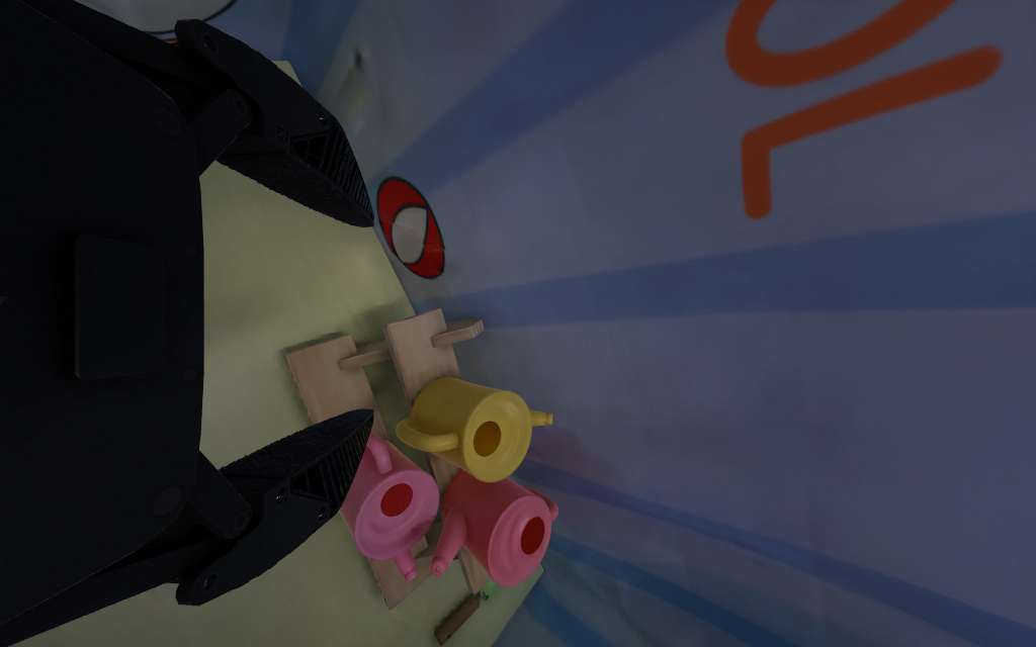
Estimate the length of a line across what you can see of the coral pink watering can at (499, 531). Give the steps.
Real size ≈ 12.9 cm
Endpoints: (443, 521), (549, 540)
Size in pixels = √((549 - 443)² + (540 - 521)²) = 108 px
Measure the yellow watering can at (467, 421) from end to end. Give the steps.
Real size ≈ 14.7 cm
Endpoints: (417, 397), (526, 451)
Size in pixels = √((526 - 417)² + (451 - 397)²) = 122 px
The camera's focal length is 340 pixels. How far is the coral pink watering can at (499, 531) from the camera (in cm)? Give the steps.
Distance = focal length × real size / size in pixels = 340 × 12.9 / 108 = 40.6 cm
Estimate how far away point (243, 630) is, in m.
0.42
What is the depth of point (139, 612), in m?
0.36
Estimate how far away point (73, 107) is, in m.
0.05
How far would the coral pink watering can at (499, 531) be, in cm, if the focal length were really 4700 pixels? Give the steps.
Distance = focal length × real size / size in pixels = 4700 × 12.9 / 108 = 561.4 cm
